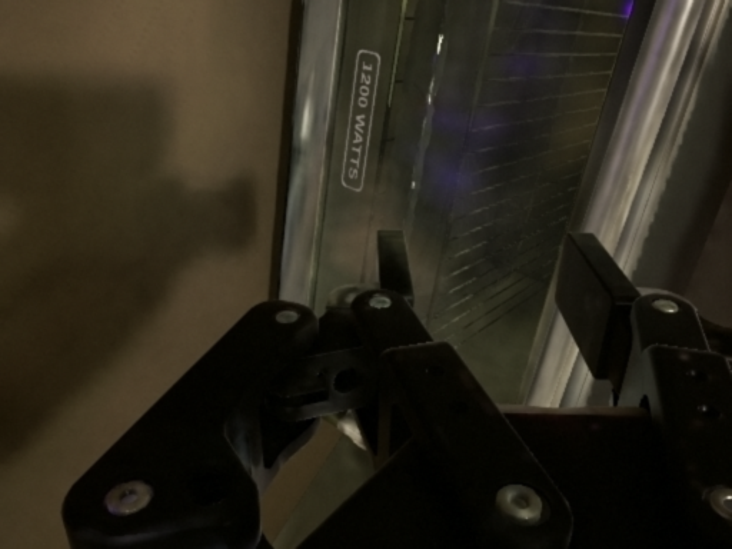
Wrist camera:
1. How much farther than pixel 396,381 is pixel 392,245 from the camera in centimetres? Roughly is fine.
6 cm
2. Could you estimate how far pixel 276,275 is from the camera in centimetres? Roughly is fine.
55 cm
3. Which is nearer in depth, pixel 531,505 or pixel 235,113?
pixel 531,505
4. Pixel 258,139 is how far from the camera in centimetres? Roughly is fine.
47 cm
